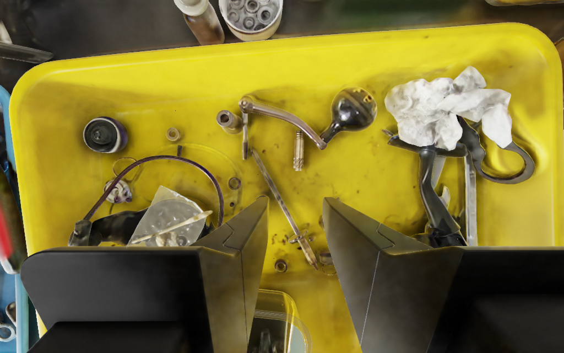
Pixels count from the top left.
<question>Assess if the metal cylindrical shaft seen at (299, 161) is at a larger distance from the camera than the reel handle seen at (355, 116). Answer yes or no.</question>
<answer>Yes.</answer>
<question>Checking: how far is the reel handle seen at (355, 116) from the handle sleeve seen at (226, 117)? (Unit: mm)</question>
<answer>Approx. 95 mm.</answer>
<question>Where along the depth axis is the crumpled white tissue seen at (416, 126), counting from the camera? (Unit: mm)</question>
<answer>Approx. 167 mm.</answer>
